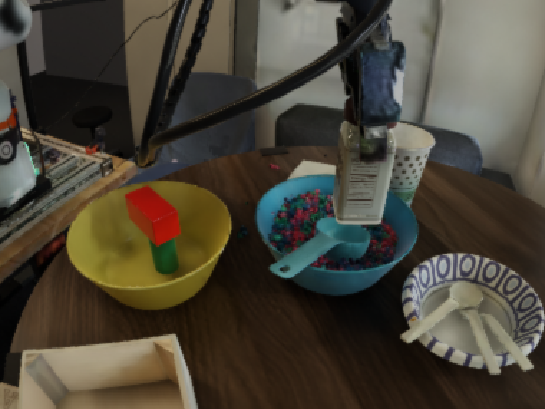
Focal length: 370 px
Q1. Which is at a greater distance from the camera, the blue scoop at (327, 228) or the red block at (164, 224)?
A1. the blue scoop

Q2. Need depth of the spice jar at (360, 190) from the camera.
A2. ~0.302 m

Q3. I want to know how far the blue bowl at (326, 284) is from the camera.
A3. ~0.351 m

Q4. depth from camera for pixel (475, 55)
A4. ~1.506 m

